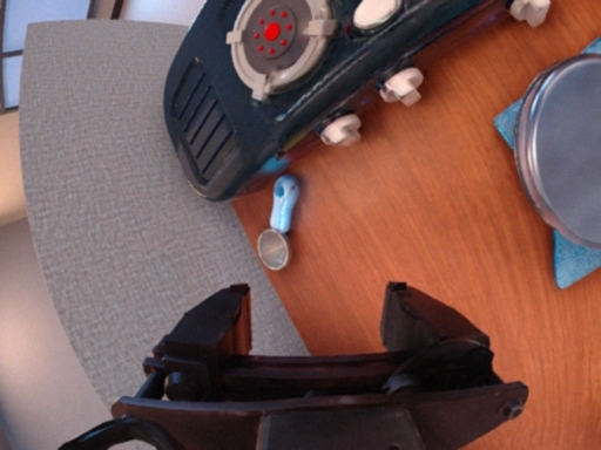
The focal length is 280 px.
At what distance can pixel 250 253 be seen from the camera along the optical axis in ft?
0.973

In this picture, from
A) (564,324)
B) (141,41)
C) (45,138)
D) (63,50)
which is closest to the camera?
(564,324)

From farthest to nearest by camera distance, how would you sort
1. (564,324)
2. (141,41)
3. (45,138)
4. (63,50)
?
1. (141,41)
2. (63,50)
3. (45,138)
4. (564,324)

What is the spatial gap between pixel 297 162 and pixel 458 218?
0.129 m

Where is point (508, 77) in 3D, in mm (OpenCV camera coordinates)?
(116, -82, 111)

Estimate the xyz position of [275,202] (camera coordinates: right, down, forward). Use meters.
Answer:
(-0.020, -0.019, 0.226)

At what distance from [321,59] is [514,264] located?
0.168 m

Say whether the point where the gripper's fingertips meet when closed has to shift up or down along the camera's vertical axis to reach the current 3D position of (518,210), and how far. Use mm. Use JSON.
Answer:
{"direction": "up", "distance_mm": 44}

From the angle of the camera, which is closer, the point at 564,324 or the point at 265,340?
the point at 564,324

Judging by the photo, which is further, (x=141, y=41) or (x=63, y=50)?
(x=141, y=41)

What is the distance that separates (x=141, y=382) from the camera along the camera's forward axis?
175 mm

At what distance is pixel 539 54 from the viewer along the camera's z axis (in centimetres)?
9.4

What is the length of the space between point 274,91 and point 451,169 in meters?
0.118

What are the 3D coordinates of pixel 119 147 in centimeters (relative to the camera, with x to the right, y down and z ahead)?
(-18.2, -7.8, 23.4)

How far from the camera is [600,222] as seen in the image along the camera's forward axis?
74 millimetres

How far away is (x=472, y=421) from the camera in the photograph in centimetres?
4.5

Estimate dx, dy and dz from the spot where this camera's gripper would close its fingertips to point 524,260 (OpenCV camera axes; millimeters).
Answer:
(130, -13, 24)

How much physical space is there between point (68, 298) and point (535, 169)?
0.999 ft

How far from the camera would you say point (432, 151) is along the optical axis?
15.5 cm

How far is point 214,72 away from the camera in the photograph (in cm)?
19.0

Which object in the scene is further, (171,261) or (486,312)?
(171,261)

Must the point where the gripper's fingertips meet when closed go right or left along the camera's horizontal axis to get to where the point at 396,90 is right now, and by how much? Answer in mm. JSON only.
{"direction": "right", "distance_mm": 42}

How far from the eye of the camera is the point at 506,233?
5.42 inches

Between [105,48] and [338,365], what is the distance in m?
0.416

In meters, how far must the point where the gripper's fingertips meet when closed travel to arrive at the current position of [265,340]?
0.182

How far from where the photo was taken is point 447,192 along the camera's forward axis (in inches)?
6.15

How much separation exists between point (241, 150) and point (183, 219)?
108mm
